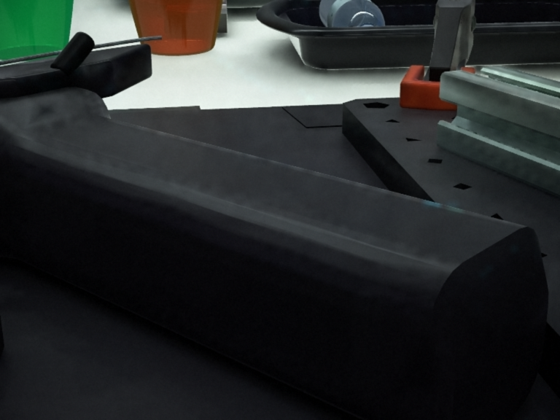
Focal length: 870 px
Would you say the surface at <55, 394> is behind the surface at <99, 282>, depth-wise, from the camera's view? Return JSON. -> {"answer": false}
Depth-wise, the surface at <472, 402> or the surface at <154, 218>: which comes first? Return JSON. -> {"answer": "surface at <472, 402>"}
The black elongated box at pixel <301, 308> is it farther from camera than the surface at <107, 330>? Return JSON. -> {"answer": false}
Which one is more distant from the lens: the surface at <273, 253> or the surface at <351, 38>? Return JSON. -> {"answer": "surface at <351, 38>"}
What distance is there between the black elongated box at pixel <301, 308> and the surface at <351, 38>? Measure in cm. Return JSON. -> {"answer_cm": 40.9}
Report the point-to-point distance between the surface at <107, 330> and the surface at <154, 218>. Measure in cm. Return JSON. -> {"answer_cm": 3.4}
